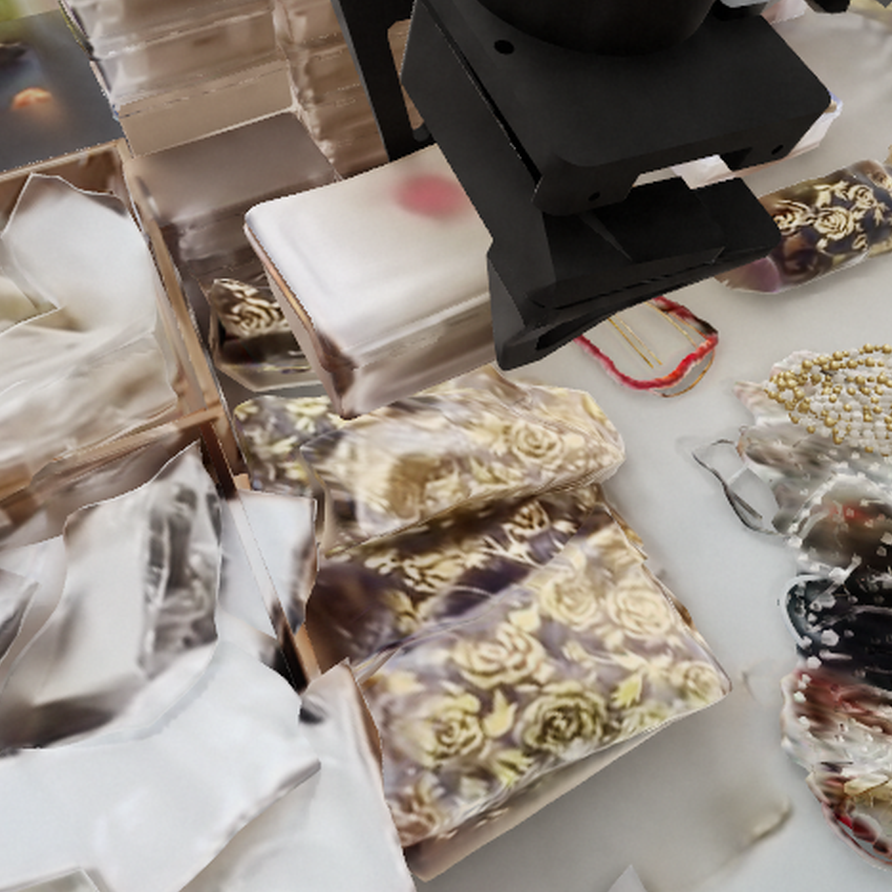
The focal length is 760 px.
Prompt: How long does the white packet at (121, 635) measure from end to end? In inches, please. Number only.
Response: 4.5

